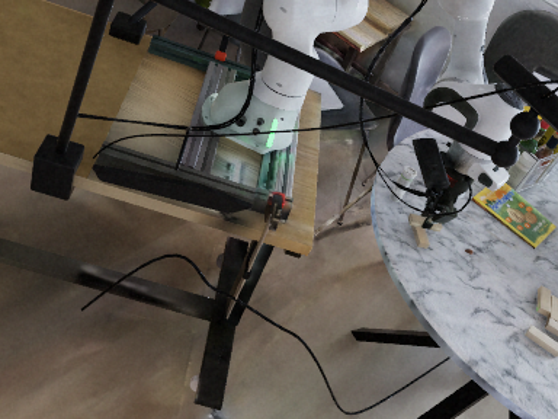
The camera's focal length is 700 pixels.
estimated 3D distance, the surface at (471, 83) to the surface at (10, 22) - 3.6 feet
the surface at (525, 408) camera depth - 4.3 feet
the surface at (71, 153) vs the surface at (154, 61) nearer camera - the surface at (71, 153)
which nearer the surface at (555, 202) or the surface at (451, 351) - the surface at (451, 351)
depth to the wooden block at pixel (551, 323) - 4.9 feet
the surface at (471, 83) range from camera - 4.4 feet
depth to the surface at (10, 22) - 5.6 feet
